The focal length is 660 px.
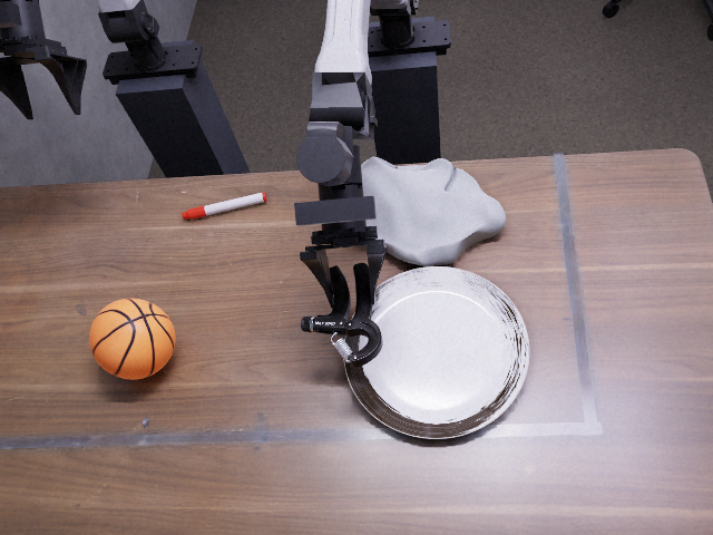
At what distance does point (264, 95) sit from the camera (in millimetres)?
2511

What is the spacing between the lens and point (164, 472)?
0.904 m

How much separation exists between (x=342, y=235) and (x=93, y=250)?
545mm

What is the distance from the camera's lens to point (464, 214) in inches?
39.35

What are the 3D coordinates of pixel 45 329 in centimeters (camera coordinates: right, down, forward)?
(-49.7, 9.9, 105.2)

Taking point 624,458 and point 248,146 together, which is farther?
point 248,146

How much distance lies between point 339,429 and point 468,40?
1992 millimetres

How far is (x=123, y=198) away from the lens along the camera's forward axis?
1171mm

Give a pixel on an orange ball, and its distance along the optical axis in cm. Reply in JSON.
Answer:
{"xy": [124, 337], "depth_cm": 89.6}

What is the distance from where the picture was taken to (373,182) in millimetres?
1028

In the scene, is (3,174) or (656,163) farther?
(3,174)

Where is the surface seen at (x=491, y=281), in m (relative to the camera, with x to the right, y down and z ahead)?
(0.202, 0.021, 0.985)

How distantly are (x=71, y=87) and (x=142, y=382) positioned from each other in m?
0.441

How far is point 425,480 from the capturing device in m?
0.850

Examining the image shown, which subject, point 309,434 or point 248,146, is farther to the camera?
point 248,146

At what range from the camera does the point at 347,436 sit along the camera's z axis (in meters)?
0.894

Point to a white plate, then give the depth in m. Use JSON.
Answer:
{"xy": [428, 352], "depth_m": 0.936}

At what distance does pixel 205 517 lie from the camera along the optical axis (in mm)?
865

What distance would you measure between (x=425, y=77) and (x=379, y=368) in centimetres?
61.1
